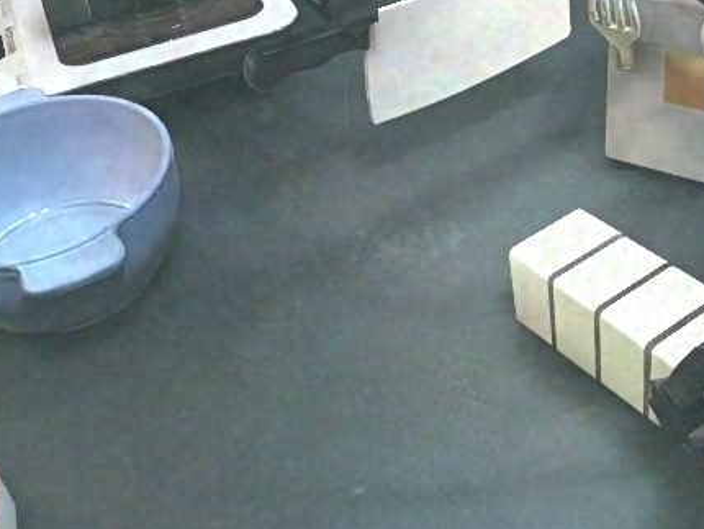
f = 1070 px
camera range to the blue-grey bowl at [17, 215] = 50.8 cm
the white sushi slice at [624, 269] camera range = 38.2 cm
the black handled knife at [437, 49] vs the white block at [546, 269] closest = The white block
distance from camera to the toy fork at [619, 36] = 42.7 cm
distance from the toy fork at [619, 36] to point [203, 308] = 20.5 cm
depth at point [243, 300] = 45.7 cm
